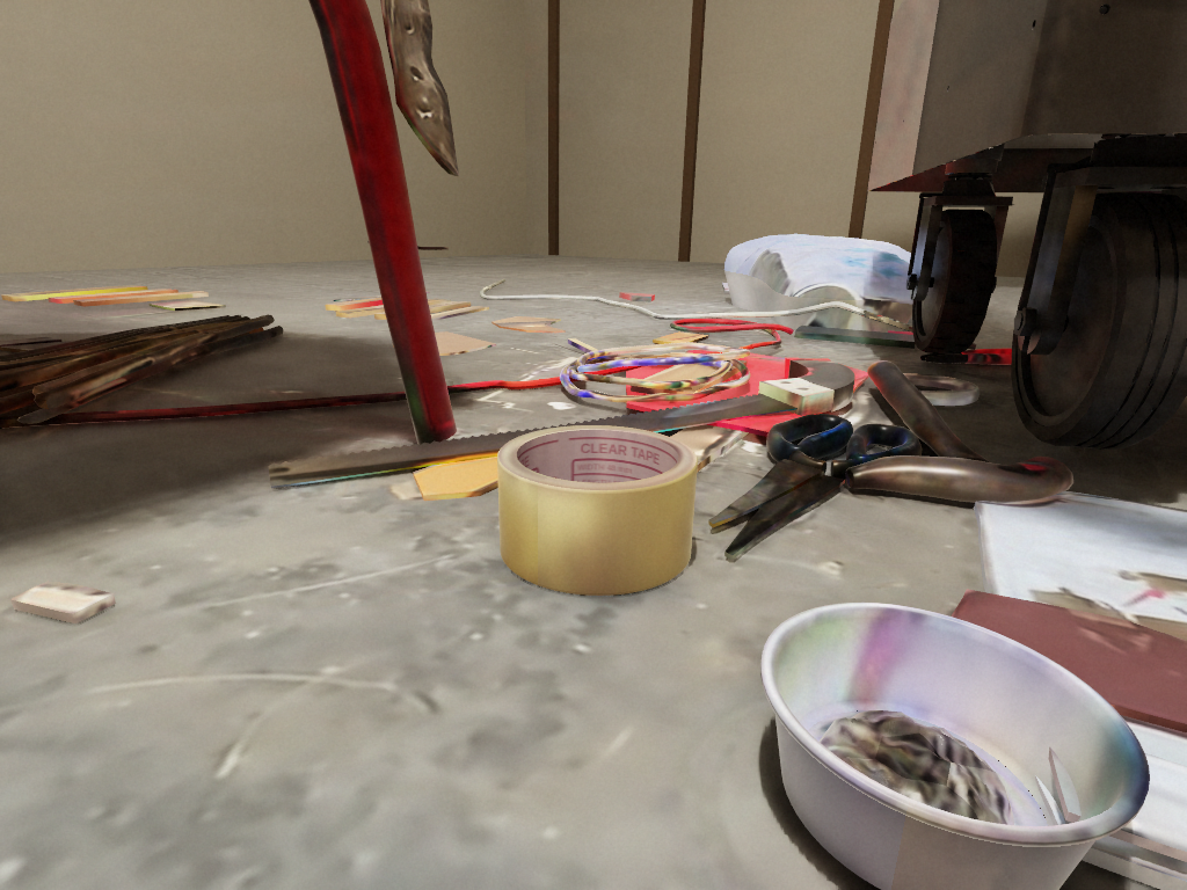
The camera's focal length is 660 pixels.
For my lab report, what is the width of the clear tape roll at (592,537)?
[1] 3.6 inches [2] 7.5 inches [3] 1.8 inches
[1]
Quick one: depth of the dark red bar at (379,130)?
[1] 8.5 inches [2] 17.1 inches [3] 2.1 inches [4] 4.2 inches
[2]
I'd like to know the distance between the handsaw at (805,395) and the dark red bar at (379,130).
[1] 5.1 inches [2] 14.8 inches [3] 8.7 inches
[2]
